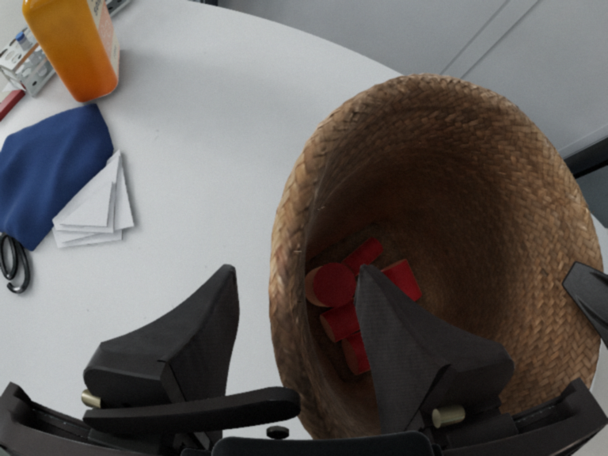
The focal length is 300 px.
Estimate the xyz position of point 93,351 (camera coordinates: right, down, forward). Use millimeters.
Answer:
(-249, 146, 270)

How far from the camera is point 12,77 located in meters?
0.27

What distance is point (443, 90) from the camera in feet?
0.52

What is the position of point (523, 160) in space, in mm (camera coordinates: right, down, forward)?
(173, -53, 186)

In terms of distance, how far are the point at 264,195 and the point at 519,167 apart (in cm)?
27.7

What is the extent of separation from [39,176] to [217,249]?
0.27 m

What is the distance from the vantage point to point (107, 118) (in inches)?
13.20

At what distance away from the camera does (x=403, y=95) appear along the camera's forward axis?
0.484 ft

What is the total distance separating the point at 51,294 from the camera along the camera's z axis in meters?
0.27

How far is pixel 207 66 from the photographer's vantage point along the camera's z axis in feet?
1.27

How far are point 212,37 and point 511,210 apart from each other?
1.578 feet

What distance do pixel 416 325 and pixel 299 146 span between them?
34.4cm

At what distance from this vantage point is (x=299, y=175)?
11.5 centimetres

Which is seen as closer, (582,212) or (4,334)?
(582,212)

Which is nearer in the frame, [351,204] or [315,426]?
[315,426]

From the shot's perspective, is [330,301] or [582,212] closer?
[582,212]

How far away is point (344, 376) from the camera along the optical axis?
31.9cm
